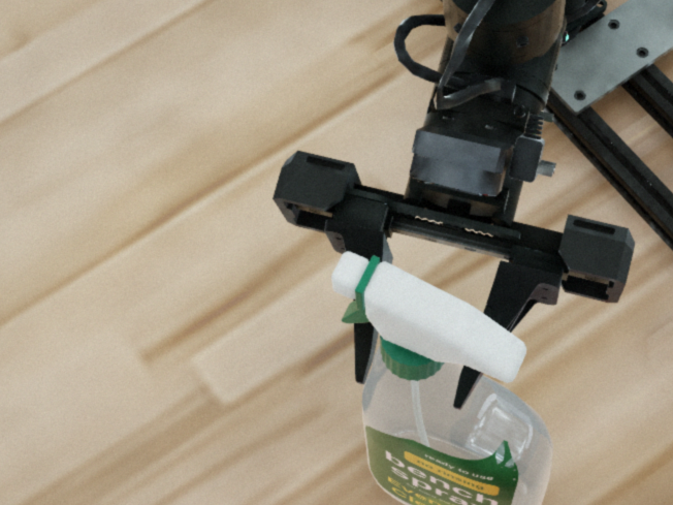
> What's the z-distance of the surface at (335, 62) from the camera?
The surface at (335, 62) appears at a camera distance of 103.8 centimeters.
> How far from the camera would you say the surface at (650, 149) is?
In camera coordinates, the surface at (650, 149) has a depth of 99.8 centimeters.
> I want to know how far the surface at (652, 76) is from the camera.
The surface at (652, 76) has a depth from the camera of 100.4 centimeters.
